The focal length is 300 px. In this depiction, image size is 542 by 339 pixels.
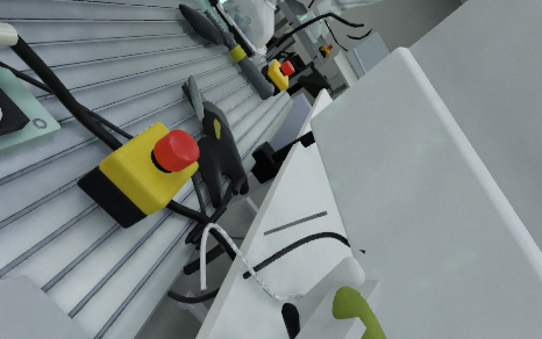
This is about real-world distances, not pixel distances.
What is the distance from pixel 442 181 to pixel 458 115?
6.0cm

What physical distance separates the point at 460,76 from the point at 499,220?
0.125 metres

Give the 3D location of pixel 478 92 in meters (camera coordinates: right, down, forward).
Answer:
(0.170, -0.064, 0.229)

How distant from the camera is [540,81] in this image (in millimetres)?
198

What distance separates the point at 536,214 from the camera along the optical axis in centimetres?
18.7

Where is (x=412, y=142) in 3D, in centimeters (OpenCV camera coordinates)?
(12.5, -2.5, 25.2)

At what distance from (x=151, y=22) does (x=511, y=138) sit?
595mm

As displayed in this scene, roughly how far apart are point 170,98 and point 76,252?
0.959ft

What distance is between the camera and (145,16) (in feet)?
1.859

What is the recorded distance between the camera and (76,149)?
347 mm

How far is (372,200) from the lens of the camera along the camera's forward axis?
27.1cm

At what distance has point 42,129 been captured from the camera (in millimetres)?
308

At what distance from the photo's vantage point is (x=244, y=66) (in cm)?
78.4

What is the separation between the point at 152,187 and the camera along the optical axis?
0.312m

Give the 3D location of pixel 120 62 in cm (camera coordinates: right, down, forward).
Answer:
(-21.6, -16.0, 45.9)

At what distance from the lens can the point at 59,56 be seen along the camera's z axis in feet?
1.250
